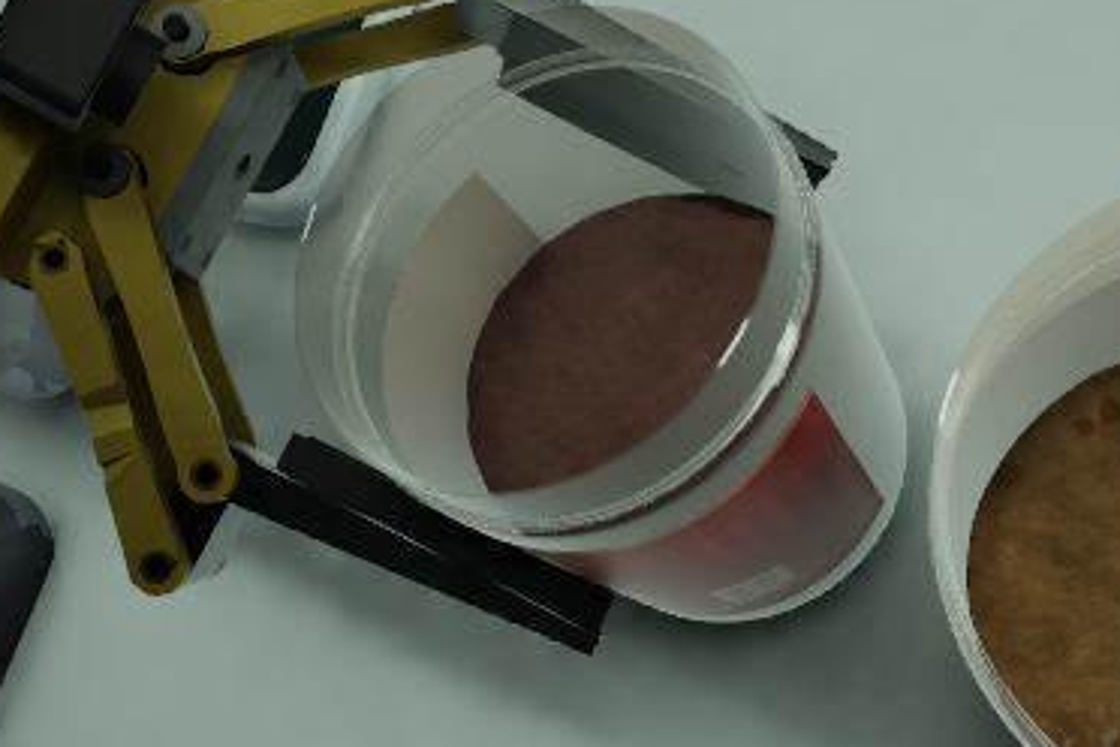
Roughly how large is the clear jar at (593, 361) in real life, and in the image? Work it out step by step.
True size ≈ 12.0 cm
Endpoints: (454, 44), (706, 619)
Apparent size = √((706 − 454)² + (619 − 44)²) = 628 px
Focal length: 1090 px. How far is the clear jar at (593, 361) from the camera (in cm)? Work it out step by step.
Distance = focal length × true size / apparent size = 1090 × 12.0 / 628 = 20.8 cm
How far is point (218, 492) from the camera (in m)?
0.195
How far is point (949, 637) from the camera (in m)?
0.231
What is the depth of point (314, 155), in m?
0.337
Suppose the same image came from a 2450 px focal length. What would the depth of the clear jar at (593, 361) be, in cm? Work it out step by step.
Distance = focal length × true size / apparent size = 2450 × 12.0 / 628 = 46.8 cm
